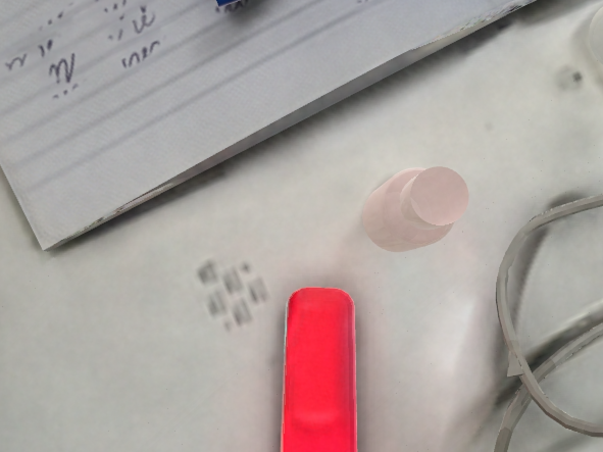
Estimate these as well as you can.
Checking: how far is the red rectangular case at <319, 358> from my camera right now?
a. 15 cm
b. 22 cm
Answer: b. 22 cm
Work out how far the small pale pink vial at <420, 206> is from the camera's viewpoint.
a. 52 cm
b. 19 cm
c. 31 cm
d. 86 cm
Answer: b. 19 cm
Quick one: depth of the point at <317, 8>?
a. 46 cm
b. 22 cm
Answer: b. 22 cm
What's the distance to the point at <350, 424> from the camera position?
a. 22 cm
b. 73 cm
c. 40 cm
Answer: a. 22 cm
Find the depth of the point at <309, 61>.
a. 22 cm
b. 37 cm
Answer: a. 22 cm
